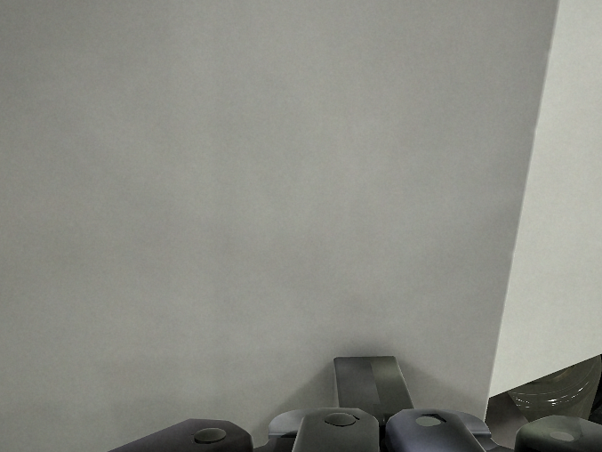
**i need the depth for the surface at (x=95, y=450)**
174 mm.

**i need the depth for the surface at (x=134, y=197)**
138 mm.

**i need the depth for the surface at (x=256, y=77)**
126 mm.

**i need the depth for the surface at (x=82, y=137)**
131 mm.

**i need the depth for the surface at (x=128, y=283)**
148 mm.

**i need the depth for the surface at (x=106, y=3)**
119 mm.

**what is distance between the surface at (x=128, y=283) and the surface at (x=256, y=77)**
46 mm.

